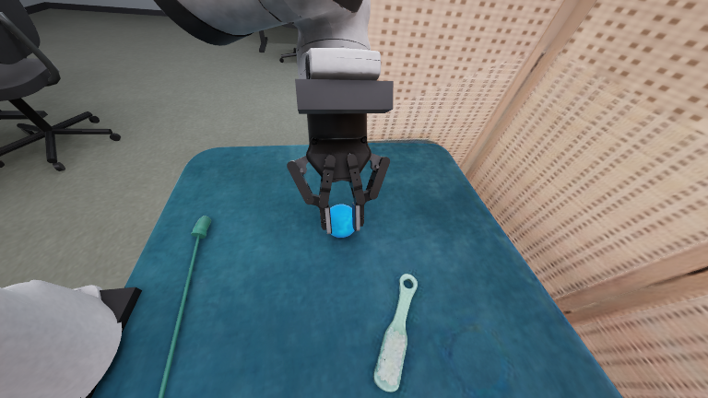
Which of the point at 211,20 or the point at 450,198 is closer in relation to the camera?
the point at 211,20

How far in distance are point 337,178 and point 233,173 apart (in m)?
0.35

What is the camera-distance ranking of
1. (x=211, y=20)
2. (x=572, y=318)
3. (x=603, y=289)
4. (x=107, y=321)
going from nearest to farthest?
(x=211, y=20) < (x=107, y=321) < (x=603, y=289) < (x=572, y=318)

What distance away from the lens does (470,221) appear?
486 millimetres

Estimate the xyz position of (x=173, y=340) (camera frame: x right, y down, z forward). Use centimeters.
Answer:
(-24.5, 19.2, 29.7)

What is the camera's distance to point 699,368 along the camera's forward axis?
0.37m

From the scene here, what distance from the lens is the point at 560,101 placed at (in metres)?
0.50

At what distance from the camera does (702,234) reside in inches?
14.01

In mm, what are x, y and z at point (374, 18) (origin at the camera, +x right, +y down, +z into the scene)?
(41, -352, 428)

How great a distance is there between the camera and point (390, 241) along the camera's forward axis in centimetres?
43.4

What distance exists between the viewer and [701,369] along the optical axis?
37.0 centimetres

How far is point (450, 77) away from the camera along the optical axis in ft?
1.74

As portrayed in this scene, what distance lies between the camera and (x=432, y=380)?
29.8 cm

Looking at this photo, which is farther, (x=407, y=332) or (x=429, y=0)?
(x=429, y=0)

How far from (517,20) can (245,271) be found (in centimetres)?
72.5

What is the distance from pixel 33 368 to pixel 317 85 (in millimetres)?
385

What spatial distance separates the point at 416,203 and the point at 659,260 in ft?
1.45

